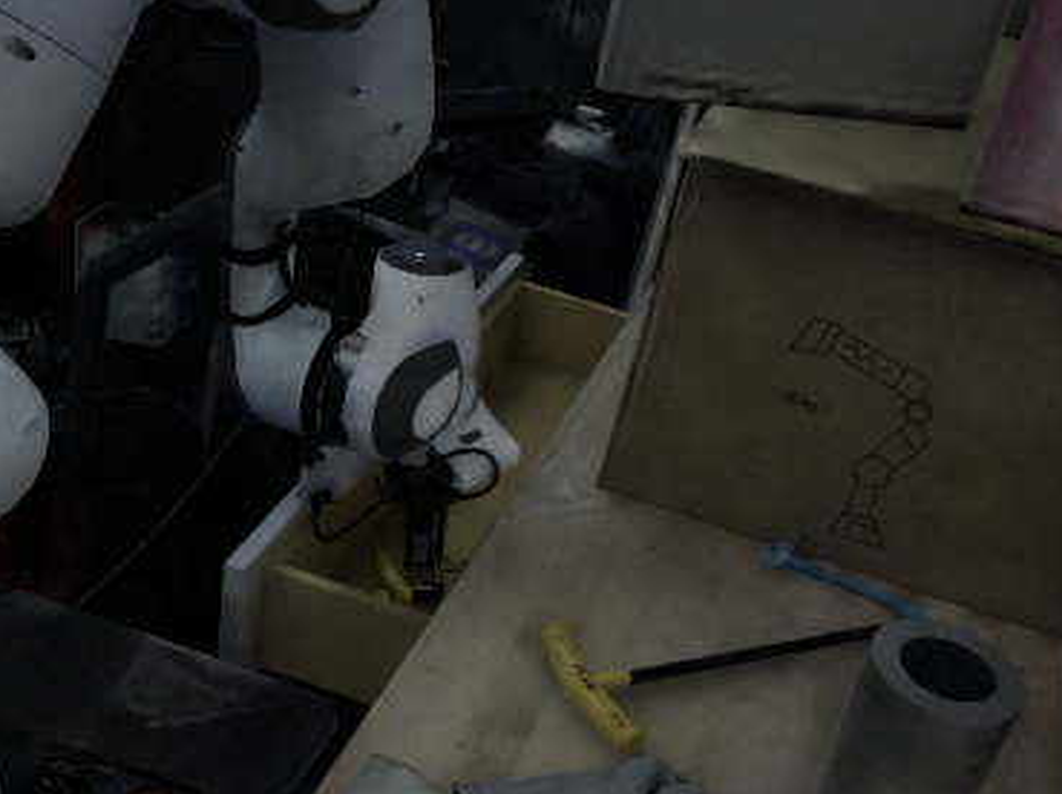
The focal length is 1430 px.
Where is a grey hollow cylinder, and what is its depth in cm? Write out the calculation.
Location: (913, 740)
Edges: (839, 722), (981, 791)
Apparent size = √((981 - 839)² + (791 - 722)²) = 158 px
Actual size ≈ 9.8 cm
Distance = focal length · actual size / apparent size = 1430 · 9.8 / 158 = 88.7 cm
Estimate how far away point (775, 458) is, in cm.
121.6
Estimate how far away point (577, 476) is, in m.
1.295
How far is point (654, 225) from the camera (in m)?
1.761
